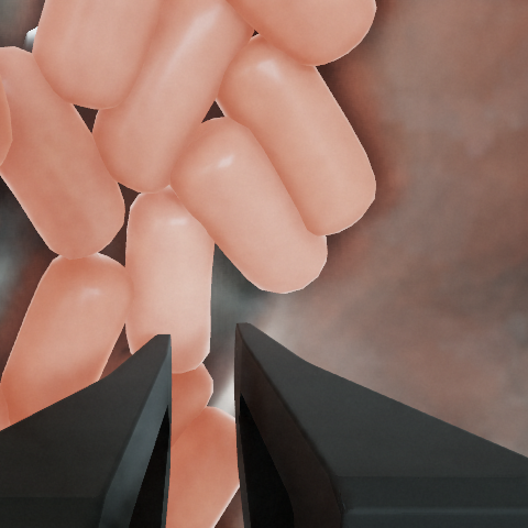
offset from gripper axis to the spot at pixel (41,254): 3.3 cm left, then 1.5 cm up.
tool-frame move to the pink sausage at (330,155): 2.3 cm right, then 3.7 cm up, then 1.0 cm forward.
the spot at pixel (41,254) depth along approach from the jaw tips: 1.5 cm.
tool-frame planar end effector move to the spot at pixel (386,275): 3.9 cm right, then 1.0 cm up.
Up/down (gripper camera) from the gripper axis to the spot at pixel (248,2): Up.
